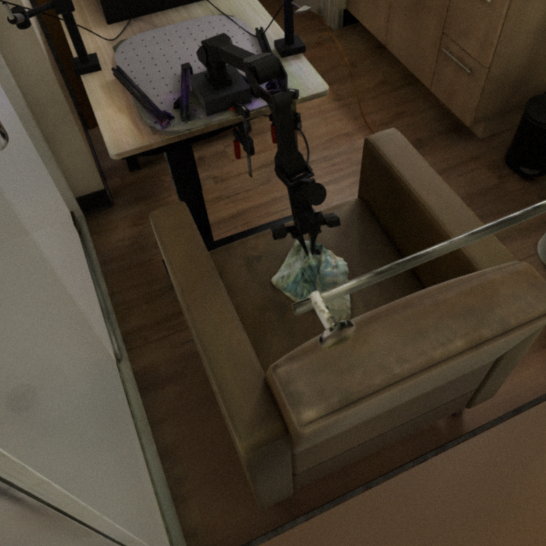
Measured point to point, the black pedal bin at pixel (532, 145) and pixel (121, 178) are 1.85 m apart.
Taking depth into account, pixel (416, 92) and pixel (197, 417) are 2.01 m apart.
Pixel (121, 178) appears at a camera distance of 2.50 m.
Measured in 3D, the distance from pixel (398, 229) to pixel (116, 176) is 1.51 m.
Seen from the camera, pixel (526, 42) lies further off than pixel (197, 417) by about 0.36 m.
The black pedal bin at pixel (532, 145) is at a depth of 2.25 m.
